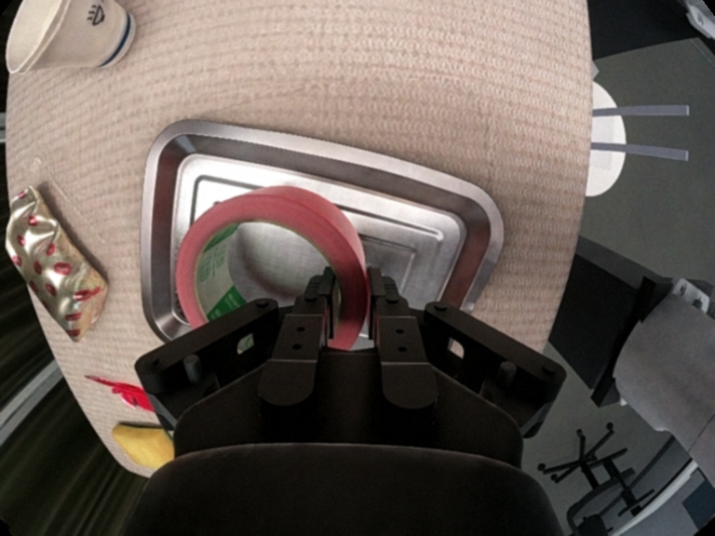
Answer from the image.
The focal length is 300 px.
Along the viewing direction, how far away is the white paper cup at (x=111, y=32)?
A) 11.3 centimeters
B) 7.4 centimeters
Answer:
A
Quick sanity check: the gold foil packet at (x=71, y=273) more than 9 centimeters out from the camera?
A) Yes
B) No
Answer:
A
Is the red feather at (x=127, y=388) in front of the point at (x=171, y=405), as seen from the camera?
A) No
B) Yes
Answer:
A
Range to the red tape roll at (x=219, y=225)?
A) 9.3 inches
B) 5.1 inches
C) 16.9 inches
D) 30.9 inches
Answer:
B
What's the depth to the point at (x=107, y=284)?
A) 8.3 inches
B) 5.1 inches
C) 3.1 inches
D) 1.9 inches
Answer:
A
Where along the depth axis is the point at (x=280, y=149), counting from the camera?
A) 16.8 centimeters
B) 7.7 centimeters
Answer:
A
